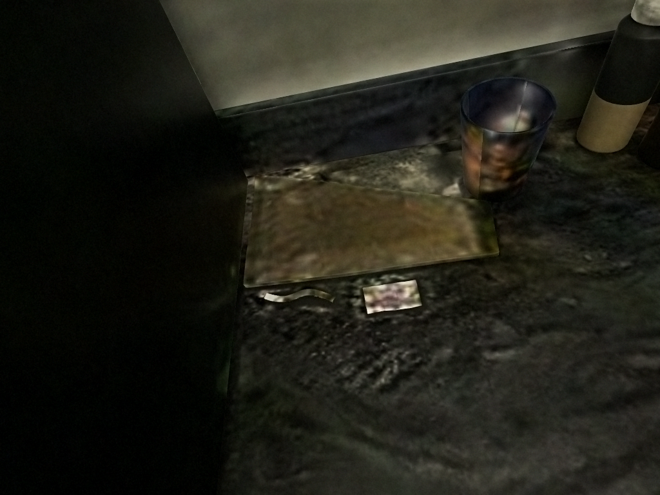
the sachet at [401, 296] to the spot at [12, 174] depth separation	22 cm
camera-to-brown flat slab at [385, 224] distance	46 cm
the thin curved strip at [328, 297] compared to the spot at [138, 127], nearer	the spot at [138, 127]
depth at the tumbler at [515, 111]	43 cm
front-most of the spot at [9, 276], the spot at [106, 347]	the spot at [9, 276]
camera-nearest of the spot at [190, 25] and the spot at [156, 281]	the spot at [156, 281]
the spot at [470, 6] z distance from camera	42 cm
